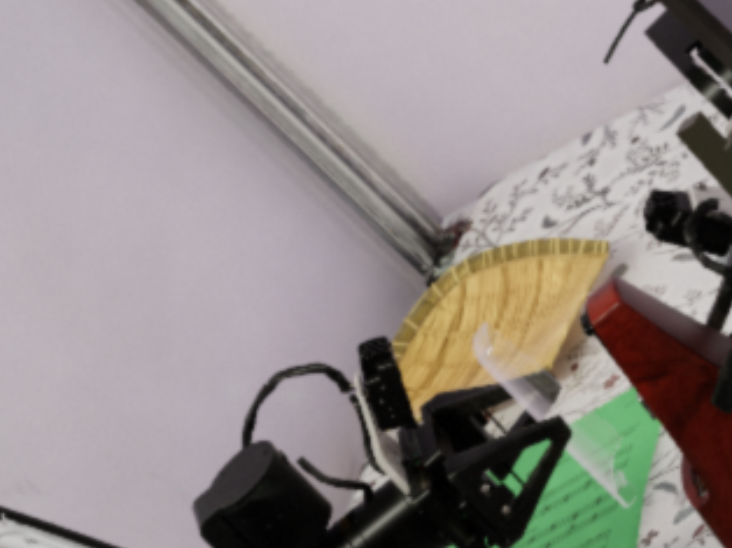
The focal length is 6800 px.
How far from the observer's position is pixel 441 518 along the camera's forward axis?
4.238 meters

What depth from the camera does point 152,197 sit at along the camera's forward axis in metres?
4.886

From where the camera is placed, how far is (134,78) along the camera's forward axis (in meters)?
4.920

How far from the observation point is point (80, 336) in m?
4.780

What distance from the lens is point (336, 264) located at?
4.998m

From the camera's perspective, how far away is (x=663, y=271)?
4691mm

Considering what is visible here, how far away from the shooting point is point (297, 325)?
494.2 centimetres

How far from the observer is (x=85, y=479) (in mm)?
4729

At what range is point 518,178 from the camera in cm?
498.6

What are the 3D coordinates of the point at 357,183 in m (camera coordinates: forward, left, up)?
(5.018, 0.006, 0.067)

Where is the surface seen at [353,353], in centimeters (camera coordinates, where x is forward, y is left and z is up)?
(497.3, 0.9, -5.8)
